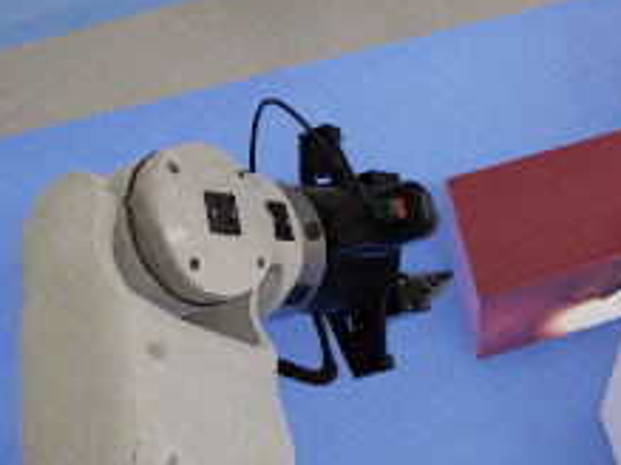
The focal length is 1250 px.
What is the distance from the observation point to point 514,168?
0.821m

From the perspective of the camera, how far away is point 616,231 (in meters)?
0.792

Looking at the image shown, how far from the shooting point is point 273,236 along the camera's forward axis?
61.2 cm

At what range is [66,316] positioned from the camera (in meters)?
0.538

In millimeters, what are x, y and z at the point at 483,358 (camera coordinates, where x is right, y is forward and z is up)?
(122, 881, -90)

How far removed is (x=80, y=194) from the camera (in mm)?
560

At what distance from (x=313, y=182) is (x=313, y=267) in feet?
0.358

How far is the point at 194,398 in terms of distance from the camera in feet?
1.703

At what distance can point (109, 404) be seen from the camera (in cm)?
50.5

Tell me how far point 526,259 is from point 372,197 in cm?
16.9

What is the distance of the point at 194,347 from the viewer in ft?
1.749

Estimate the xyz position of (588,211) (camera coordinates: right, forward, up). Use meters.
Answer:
(0.180, 0.801, 0.014)

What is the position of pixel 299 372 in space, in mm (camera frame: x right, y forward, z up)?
(-6, 719, -80)

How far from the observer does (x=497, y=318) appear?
82.1cm
